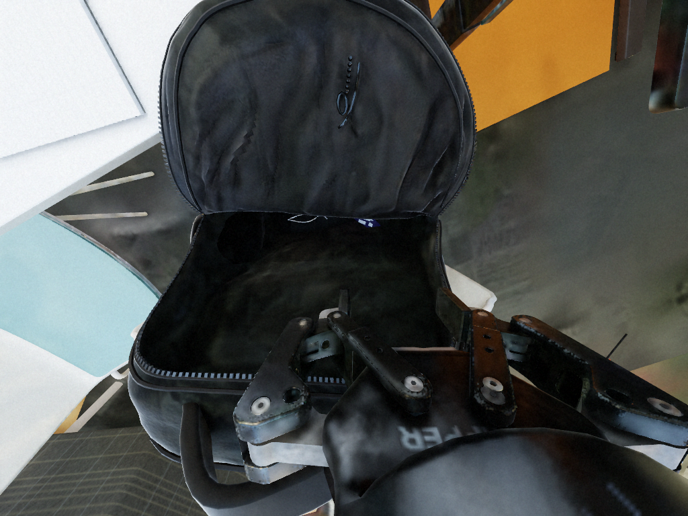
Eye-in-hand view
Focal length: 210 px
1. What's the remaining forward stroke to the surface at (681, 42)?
approx. 7.4cm
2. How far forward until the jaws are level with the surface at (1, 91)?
approx. 6.0cm
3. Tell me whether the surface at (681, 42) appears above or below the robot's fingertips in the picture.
above
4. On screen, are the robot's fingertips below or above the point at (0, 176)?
below
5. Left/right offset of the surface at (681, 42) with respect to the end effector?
right by 25.5cm
